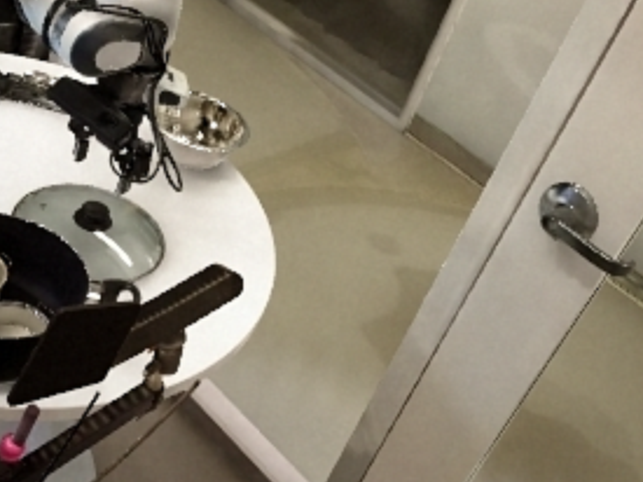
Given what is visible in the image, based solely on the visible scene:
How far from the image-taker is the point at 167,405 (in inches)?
91.09

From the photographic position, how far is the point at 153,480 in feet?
6.990

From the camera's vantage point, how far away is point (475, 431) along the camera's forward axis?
1789 mm

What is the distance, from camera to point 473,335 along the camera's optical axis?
5.709 ft

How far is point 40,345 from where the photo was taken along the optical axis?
2.517 ft

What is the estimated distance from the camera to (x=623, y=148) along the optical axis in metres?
1.487

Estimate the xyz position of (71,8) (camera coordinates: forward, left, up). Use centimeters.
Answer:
(121.2, 31.5, 29.3)

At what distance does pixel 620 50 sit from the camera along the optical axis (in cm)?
145.2

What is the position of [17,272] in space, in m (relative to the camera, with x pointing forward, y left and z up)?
(1.391, 0.439, -0.046)

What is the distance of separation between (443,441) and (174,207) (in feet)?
2.132

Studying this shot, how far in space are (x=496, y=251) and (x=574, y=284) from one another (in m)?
0.137

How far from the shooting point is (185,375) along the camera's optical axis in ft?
4.523

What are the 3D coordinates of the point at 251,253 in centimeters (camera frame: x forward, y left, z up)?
(165.5, 11.9, -2.1)

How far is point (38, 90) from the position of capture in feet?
5.795

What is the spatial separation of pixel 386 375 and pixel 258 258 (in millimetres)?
398
